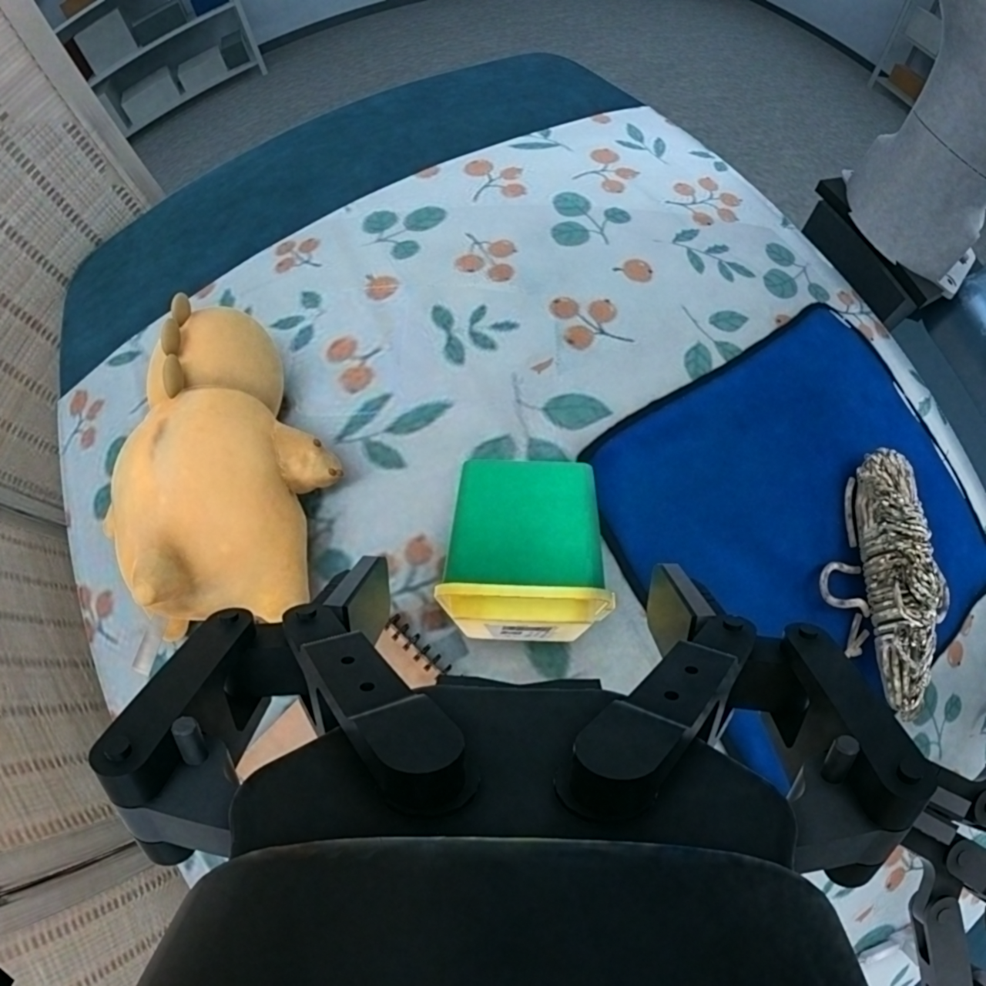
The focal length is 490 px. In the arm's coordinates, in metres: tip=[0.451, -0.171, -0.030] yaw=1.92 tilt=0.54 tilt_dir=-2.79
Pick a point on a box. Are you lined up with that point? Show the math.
Box: pixel (545, 570)
Going straight down, the gripper lands at: (519, 593)
Offset right in the picture ~ 0.011 m
Offset up in the picture ~ 0.010 m
Picture right, in the arm's axes = (cos(yaw), sin(yaw)) = (cos(1.92), sin(1.92)) = (-0.342, 0.940)
Picture up, in the arm's axes = (-sin(yaw), cos(yaw)) = (-0.940, -0.342)
Move = offset right * picture right + offset up * picture up = 0.011 * (-0.342, 0.940) + 0.010 * (-0.940, -0.342) = (-0.013, 0.007) m
Target = tip + move = (0.451, -0.171) + (-0.013, 0.007) = (0.438, -0.164) m
Length of the move = sqrt((-0.013)**2 + 0.007**2) = 0.015 m
Lined up (within 0.02 m)? 0.015 < 0.02, so yes
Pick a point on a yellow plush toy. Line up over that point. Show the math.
Yellow plush toy: pixel (195, 447)
Going straight down, the gripper lands at: (519, 593)
Offset right in the picture ~ -0.154 m
Offset up in the picture ~ 0.058 m
Picture right, in the arm's axes = (cos(yaw), sin(yaw)) = (cos(1.92), sin(1.92)) = (-0.342, 0.940)
Picture up, in the arm's axes = (-sin(yaw), cos(yaw)) = (-0.940, -0.342)
Move = offset right * picture right + offset up * picture up = -0.154 * (-0.342, 0.940) + 0.058 * (-0.940, -0.342) = (-0.002, -0.165) m
Target = tip + move = (0.451, -0.171) + (-0.002, -0.165) = (0.449, -0.336) m
Length of the move = sqrt((-0.002)**2 + (-0.165)**2) = 0.165 m
Lined up already (within 0.02 m)? 0.165 >= 0.02, so no
